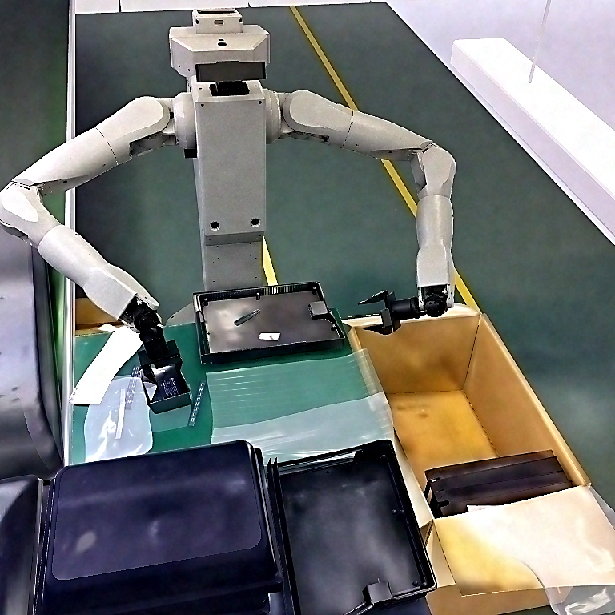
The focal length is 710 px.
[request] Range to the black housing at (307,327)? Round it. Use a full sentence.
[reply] The black housing at (307,327) sits 2.2 m from the camera.
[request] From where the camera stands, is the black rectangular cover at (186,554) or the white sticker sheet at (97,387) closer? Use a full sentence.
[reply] When the black rectangular cover at (186,554) and the white sticker sheet at (97,387) are compared by distance to the camera, the closer is the black rectangular cover.
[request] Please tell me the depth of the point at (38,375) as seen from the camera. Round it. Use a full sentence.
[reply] Looking through the camera, the point at (38,375) is about 1.8 m away.
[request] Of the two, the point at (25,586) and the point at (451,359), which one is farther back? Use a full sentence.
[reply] Of the point at (25,586) and the point at (451,359), the more remote from the camera is the point at (451,359).
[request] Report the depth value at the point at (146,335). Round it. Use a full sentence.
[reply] Looking through the camera, the point at (146,335) is about 1.8 m away.
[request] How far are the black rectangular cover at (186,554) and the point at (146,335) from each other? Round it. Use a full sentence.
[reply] Measured in 3D, the distance from the black rectangular cover at (186,554) to the point at (146,335) is 0.6 m.
